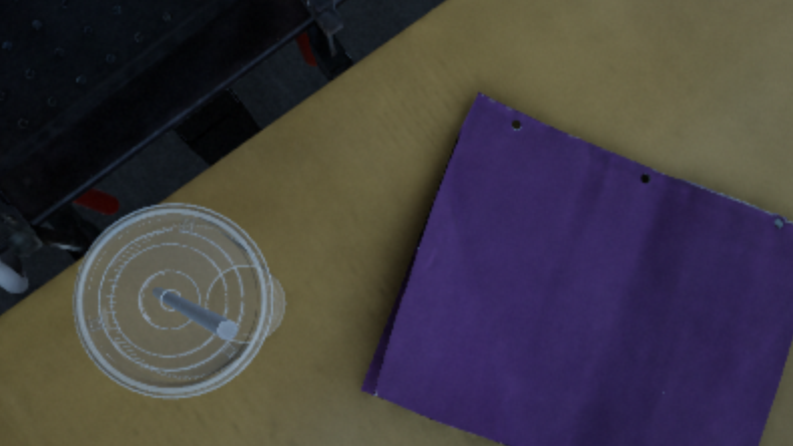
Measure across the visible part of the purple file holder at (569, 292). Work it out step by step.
True span ~ 29.0 cm
Edges: (417, 241), (780, 380)
Apparent span = sqrt((780 - 417)**2 + (380 - 241)**2) = 389 px
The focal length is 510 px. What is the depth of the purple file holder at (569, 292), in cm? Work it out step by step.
Distance from the camera = focal length * true span / apparent span = 510 * 29.0 / 389 = 38.0 cm
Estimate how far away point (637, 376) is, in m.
0.37
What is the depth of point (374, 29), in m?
1.13
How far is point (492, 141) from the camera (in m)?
0.38
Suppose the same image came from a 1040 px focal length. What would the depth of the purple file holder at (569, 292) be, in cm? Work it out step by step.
Distance from the camera = focal length * true span / apparent span = 1040 * 29.0 / 389 = 77.5 cm
